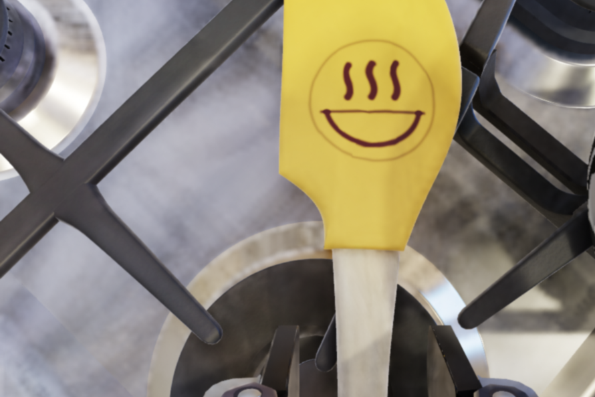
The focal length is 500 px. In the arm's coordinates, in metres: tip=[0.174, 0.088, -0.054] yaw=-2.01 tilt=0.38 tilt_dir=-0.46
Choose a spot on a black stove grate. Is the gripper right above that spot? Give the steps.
Black stove grate: pixel (48, 205)
Where the gripper would land: (364, 354)
Error right in the image ≈ -0.107 m
Error up in the image ≈ 0.048 m
Image right, in the arm's axes = (cos(yaw), sin(yaw)) = (cos(-2.01), sin(-2.01)) = (-0.425, -0.905)
Image up, in the arm's axes = (-sin(yaw), cos(yaw)) = (0.905, -0.425)
Move = error right × image right + error up × image up = -0.107 × (-0.425, -0.905) + 0.048 × (0.905, -0.425) = (0.089, 0.076) m
New position = tip + move = (0.174, 0.088) + (0.089, 0.076) = (0.263, 0.164) m
Length of the move = √(0.089² + 0.076²) = 0.117 m
Lined up (within 0.02 m)? 0.117 ≥ 0.02, so no
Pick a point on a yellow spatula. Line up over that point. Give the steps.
Yellow spatula: pixel (349, 162)
Where the gripper would land: (364, 354)
Error right in the image ≈ -0.005 m
Error up in the image ≈ 0.061 m
Image right, in the arm's axes = (cos(yaw), sin(yaw)) = (cos(-2.01), sin(-2.01)) = (-0.425, -0.905)
Image up, in the arm's axes = (-sin(yaw), cos(yaw)) = (0.905, -0.425)
Move = error right × image right + error up × image up = -0.005 × (-0.425, -0.905) + 0.061 × (0.905, -0.425) = (0.057, -0.021) m
New position = tip + move = (0.174, 0.088) + (0.057, -0.021) = (0.231, 0.067) m
Length of the move = √(0.057² + (-0.021)²) = 0.061 m
Already lined up (within 0.02 m)? 0.061 ≥ 0.02, so no
